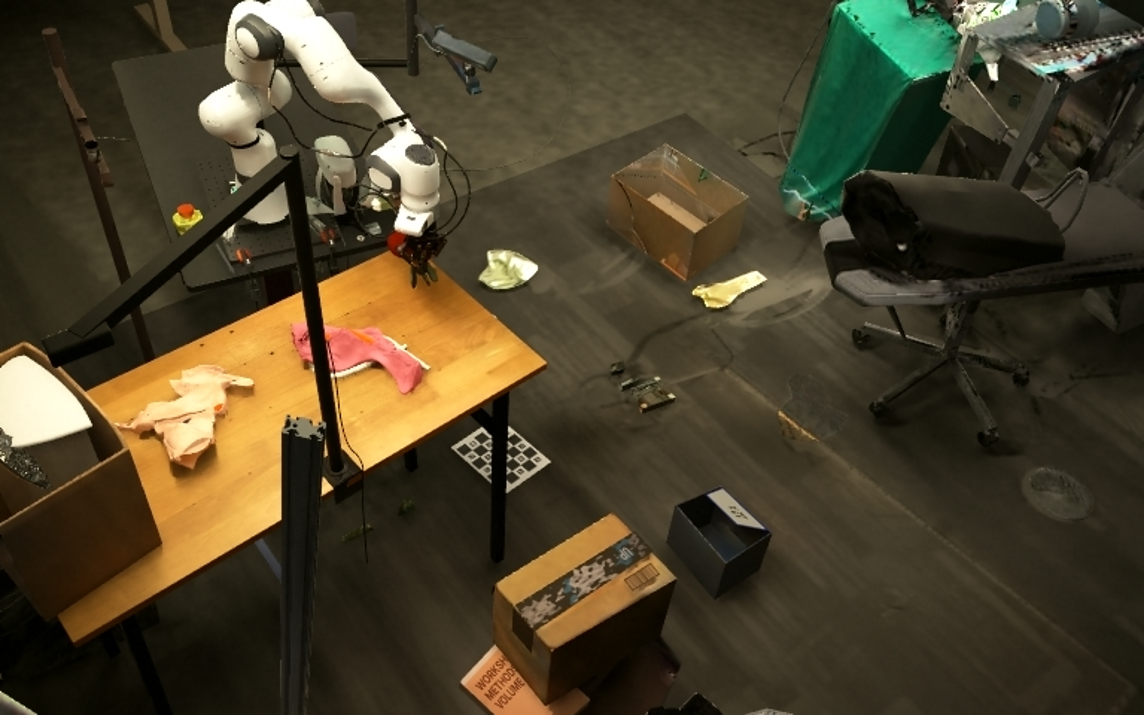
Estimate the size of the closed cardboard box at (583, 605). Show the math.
Physical size ≈ 41.3 cm
Edges: (504, 655), (658, 559)
Size in pixels = √((658 - 504)² + (655 - 559)²) = 181 px
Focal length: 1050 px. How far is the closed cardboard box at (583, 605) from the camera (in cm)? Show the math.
Distance from the camera = focal length × physical size / size in pixels = 1050 × 41.3 / 181 = 239.6 cm
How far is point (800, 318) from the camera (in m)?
4.13
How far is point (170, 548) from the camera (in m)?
2.19
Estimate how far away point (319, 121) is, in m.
3.29
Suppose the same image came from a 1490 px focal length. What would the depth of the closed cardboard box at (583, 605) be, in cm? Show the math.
Distance from the camera = focal length × physical size / size in pixels = 1490 × 41.3 / 181 = 340.0 cm
